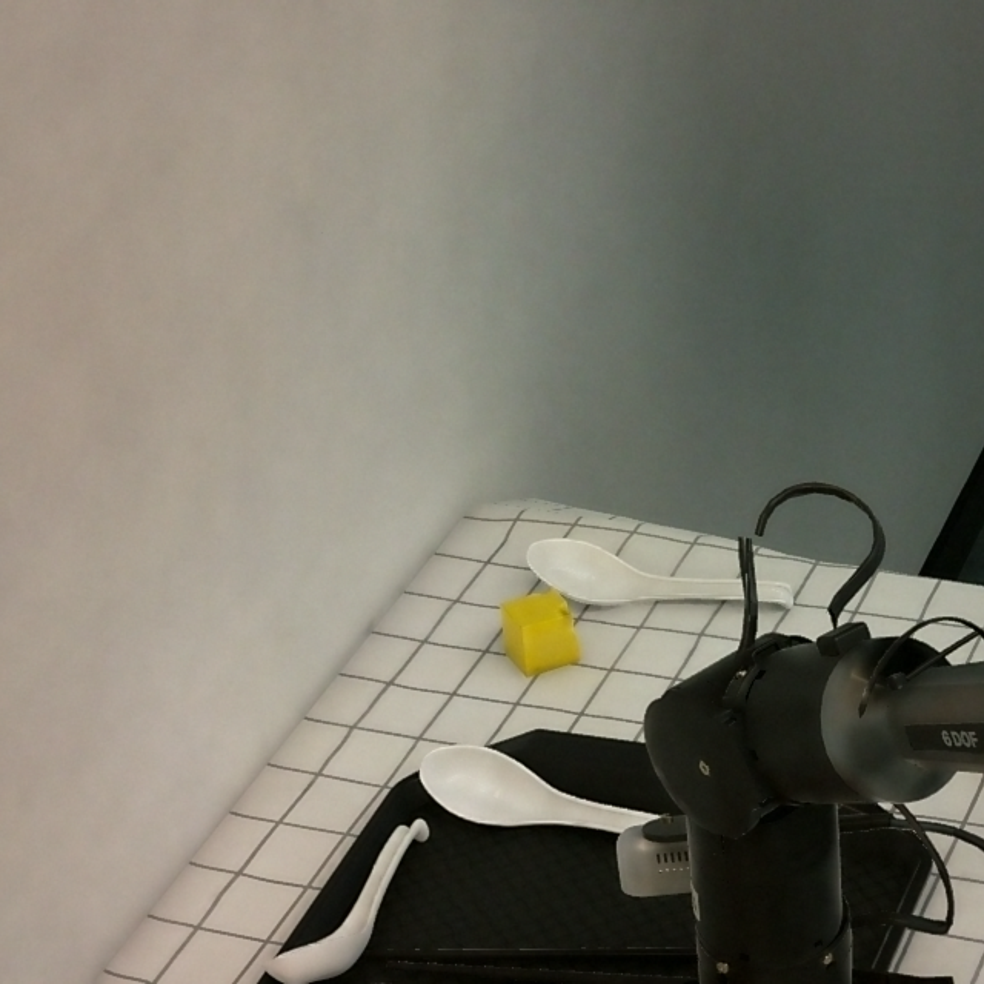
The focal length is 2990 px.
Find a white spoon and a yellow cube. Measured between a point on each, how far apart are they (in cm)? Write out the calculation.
White spoon: pixel (571, 577), depth: about 181.3 cm
Yellow cube: pixel (525, 638), depth: about 172.7 cm
Offset in the image plane: about 4.0 cm
Depth offset = 181.3 - 172.7 = 8.6 cm
Straight-line distance = sqrt(offset in the image plane^2 + depth offset^2) = sqrt(4.0^2 + 8.6^2) = 9.5 cm
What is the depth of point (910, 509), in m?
3.05
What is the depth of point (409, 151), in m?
1.77
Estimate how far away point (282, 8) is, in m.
1.59
